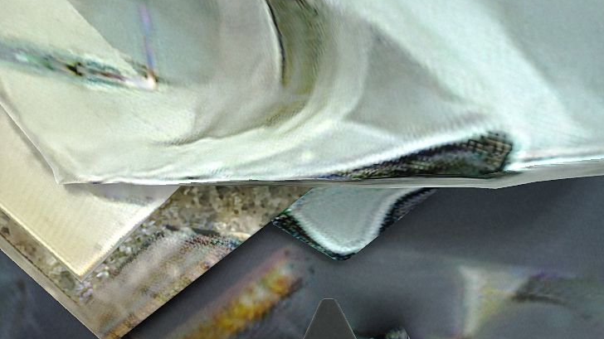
Question: distance left right from fingers to the granite stone slab at <103, 296>? I need it in inches.
Answer: Should be 4 inches to the left.

Question: What's the lateral misalignment of the spot at <484, 218> relative to the jaws? I need it in inches.
Answer: I'd say 3 inches to the right.

Question: Give the sideways, vertical and forward/back distances from the fingertips to the spot at <452, 138>. I need it in inches.
Answer: Roughly 1 inch to the right, 2 inches up and 0 inches forward.

Question: In the image from the wrist camera, what shift lines the gripper up on the spot at <458, 17>? I need it in inches.
Answer: Slide 1 inch to the right and 3 inches up.

